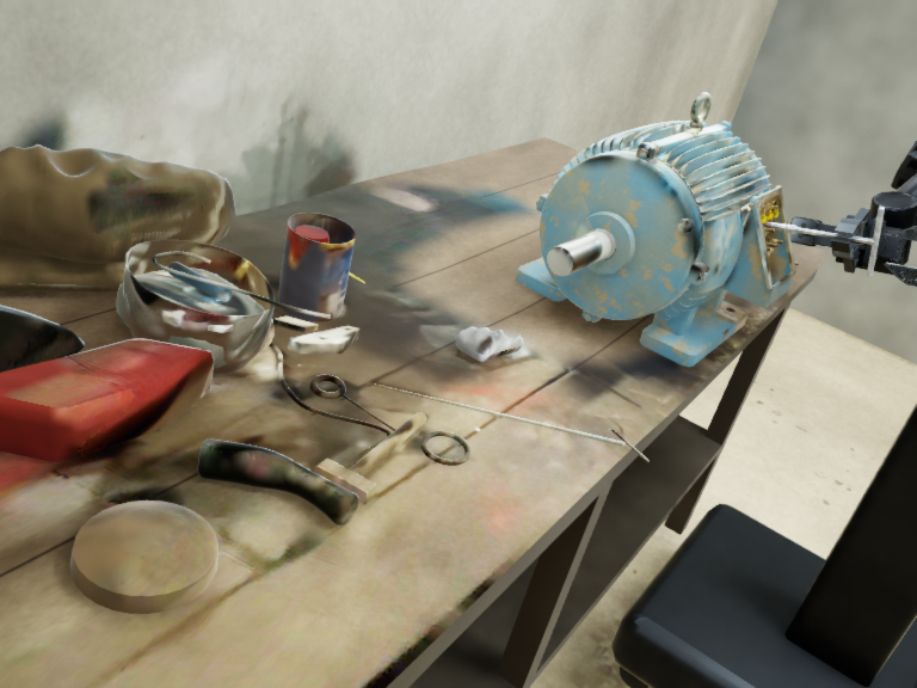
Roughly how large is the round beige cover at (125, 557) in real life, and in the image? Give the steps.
Physical size ≈ 11.8 cm
Endpoints: (71, 557), (217, 557)
Size in pixels = 217 − 71 = 146 px
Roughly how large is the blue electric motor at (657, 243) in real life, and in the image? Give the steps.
Physical size ≈ 40.9 cm
Endpoints: (583, 149), (731, 335)
Size in pixels = √((731 − 583)² + (335 − 149)²) = 238 px
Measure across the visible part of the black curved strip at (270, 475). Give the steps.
Physical size ≈ 16.5 cm
Endpoints: (200, 451), (358, 506)
Size in pixels = √((358 − 200)² + (506 − 451)²) = 167 px
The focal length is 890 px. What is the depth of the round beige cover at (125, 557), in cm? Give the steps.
Distance = focal length × physical size / size in pixels = 890 × 11.8 / 146 = 71.9 cm
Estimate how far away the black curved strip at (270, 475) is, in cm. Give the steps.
Distance = focal length × physical size / size in pixels = 890 × 16.5 / 167 = 87.9 cm
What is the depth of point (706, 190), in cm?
129.8
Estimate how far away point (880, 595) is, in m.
1.689
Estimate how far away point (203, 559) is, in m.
0.773
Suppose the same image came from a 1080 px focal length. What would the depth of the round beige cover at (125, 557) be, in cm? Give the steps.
Distance = focal length × physical size / size in pixels = 1080 × 11.8 / 146 = 87.3 cm
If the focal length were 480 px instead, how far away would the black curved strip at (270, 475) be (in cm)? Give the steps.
Distance = focal length × physical size / size in pixels = 480 × 16.5 / 167 = 47.4 cm
